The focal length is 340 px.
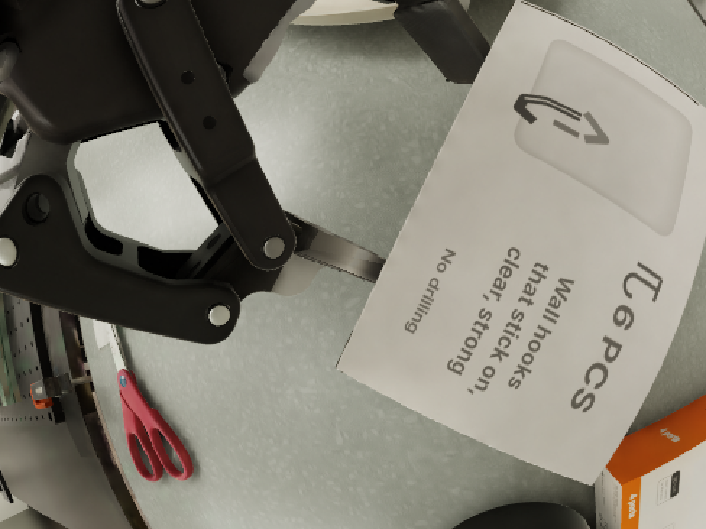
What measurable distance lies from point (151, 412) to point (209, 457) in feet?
0.178

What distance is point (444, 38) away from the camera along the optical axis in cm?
9.0

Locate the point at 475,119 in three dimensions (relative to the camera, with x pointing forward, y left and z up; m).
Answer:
(0.080, -0.031, 0.039)

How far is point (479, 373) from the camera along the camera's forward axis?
0.076 meters

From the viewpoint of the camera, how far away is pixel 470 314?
78 millimetres

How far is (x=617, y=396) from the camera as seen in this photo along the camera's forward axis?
0.215 feet

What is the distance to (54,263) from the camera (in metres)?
0.045

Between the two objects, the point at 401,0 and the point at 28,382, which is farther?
the point at 28,382

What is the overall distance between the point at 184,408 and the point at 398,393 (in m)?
0.193

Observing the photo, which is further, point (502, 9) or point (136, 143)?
point (136, 143)

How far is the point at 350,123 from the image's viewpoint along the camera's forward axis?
0.186 metres

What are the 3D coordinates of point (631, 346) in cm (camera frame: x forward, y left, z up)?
(6.6, -7.3, -2.1)

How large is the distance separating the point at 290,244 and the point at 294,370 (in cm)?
13.0

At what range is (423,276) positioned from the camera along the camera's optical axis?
3.20 inches

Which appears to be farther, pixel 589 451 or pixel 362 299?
pixel 362 299

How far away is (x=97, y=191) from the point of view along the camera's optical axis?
0.797 ft

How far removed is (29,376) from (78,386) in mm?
97
